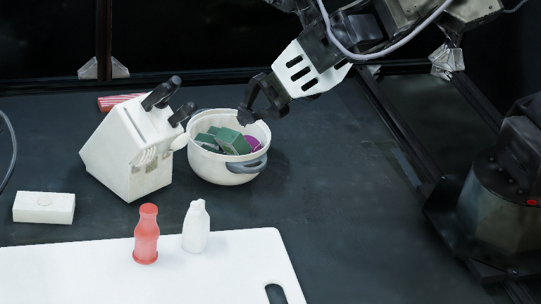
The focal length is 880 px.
**Question:** Estimate depth: the black handled knife seen at (189, 108). I need it in millimeters.
**Answer:** 1053

**Question:** What's the distance from my viewpoint to the red bottle seen at (149, 235)? I need it in millimeters.
**Answer:** 1010

**Question:** Compute the depth of the white bottle seen at (194, 243) in camera coordinates. I need it in millimeters.
**Answer:** 1049

**Question:** Guess how far the white spoon seen at (178, 146) is from the lens. I need it in millimeters.
**Answer:** 1094

**Question:** Tell me the distance from the camera to the point at (139, 244). I need it in millimeters.
**Answer:** 1019

**Question:** What is the distance between the camera and the point at (297, 113)? I need it in millimeters.
**Answer:** 1360

**Question:** I'd like to know the distance between the black handled knife seen at (189, 108) and the white bottle seen at (194, 243). I need it in millimeters.
**Answer:** 162

**Question:** I want to know how far the point at (176, 197) is from the camera. I need it in millimeters.
**Answer:** 1155

